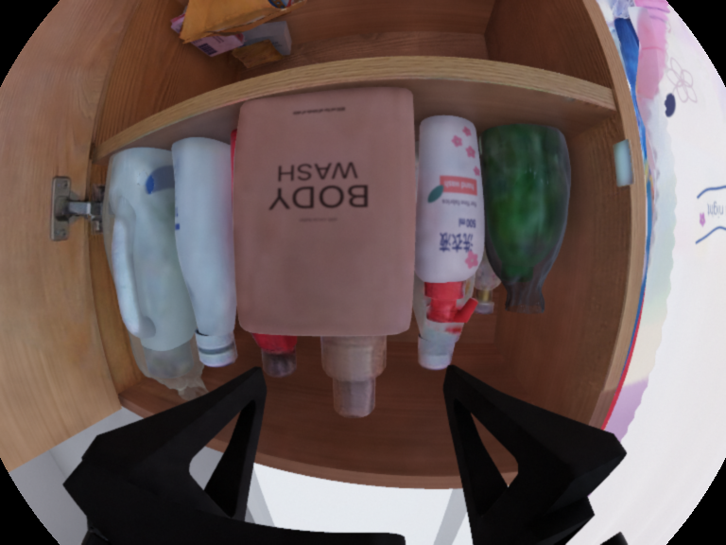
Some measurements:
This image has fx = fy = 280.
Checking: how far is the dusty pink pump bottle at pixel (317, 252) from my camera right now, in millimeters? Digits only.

157

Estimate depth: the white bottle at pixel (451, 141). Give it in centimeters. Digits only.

18.0

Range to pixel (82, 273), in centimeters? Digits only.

18.4

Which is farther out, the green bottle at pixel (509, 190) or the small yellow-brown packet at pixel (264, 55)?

small yellow-brown packet

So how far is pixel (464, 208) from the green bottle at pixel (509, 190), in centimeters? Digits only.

4.1

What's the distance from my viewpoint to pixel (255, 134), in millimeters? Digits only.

148

